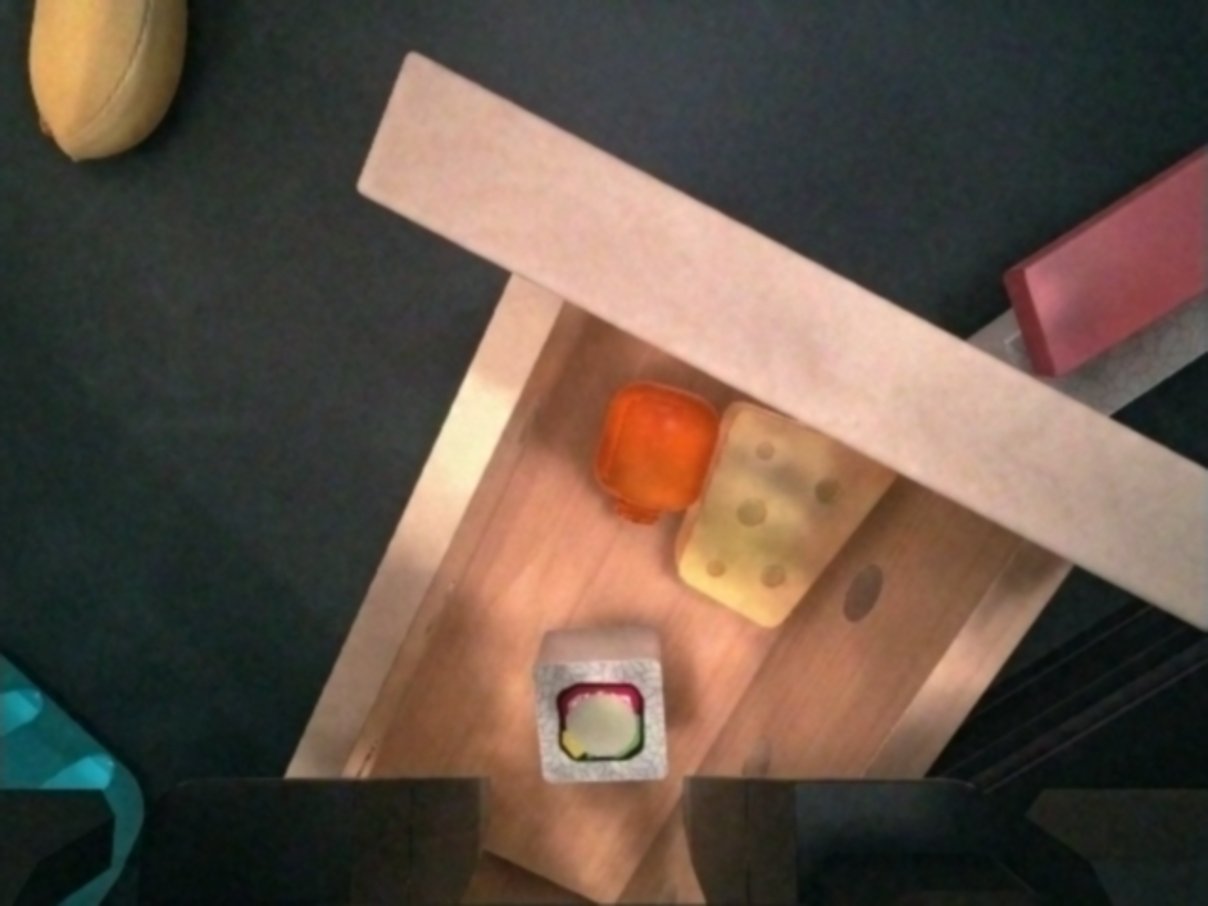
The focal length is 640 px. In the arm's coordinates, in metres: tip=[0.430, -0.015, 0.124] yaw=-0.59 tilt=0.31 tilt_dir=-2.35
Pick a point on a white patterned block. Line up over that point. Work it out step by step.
White patterned block: pixel (612, 672)
Spot straight below the gripper: (594, 725)
Gap right in the picture ≈ 0.005 m
Gap up in the picture ≈ 0.016 m
Picture right, in the arm's axes = (cos(yaw), sin(yaw)) = (cos(-0.59), sin(-0.59)) = (0.831, -0.556)
Picture up, in the arm's axes = (-sin(yaw), cos(yaw)) = (0.556, 0.831)
Move = gap right × picture right + gap up × picture up = 0.005 × (0.831, -0.556) + 0.016 × (0.556, 0.831) = (0.013, 0.011) m
Target = tip + move = (0.430, -0.015) + (0.013, 0.011) = (0.443, -0.004) m
Distance to move = √(0.013² + 0.011²) = 0.017 m
Already lined up (within 0.02 m)? 0.017 < 0.02, so yes
